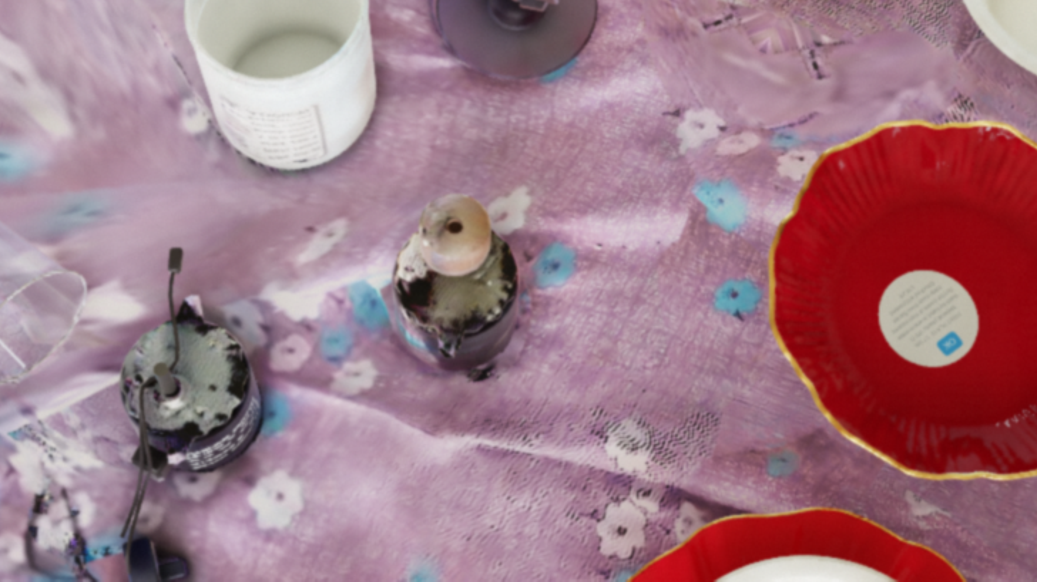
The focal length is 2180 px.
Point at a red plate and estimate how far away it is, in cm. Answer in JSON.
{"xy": [920, 272], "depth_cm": 101.2}
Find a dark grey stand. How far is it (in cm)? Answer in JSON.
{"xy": [527, 14], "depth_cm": 114.5}
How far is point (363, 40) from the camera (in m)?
1.049
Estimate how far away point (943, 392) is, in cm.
98.9
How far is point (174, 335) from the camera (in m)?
1.010
